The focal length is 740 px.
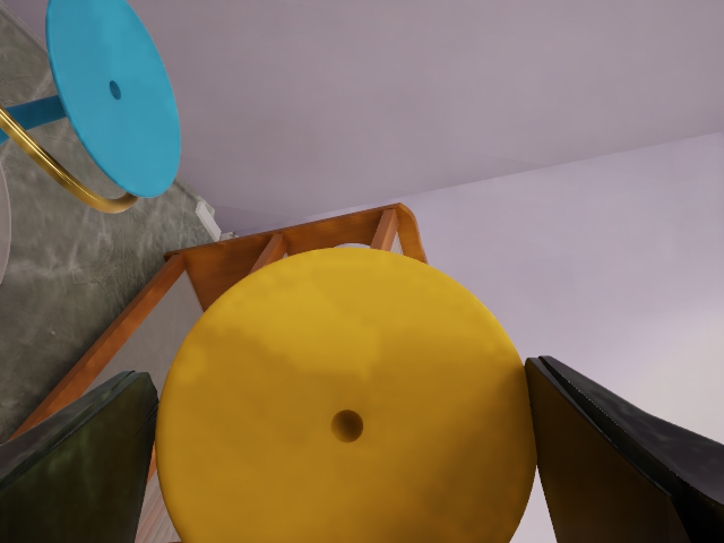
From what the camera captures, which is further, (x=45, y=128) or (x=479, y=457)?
(x=45, y=128)

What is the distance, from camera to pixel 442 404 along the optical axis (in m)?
0.148

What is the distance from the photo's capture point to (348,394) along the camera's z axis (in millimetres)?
150

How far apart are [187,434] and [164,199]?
80.6 centimetres

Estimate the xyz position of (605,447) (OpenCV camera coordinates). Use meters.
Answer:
(0.033, 0.024, 0.102)

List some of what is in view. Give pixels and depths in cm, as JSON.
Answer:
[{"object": "wine glass rack", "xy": [59, 177], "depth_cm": 21.8}, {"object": "blue wine glass", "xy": [122, 75], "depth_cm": 25.5}]

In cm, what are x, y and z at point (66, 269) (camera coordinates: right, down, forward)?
(-28.6, -0.2, 71.6)

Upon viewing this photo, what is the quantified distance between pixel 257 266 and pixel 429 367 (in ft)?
2.090

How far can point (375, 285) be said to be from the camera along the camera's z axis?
156mm

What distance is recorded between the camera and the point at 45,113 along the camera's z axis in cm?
25.1

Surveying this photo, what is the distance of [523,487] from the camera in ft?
0.461

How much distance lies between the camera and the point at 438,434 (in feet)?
0.479

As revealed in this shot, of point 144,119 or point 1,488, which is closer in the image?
point 1,488

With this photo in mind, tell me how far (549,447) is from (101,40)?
19.6cm

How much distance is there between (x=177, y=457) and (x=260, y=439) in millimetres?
16

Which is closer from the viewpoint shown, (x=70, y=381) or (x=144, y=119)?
(x=144, y=119)

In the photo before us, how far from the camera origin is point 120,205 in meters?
0.241

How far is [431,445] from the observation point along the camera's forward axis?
5.73 inches
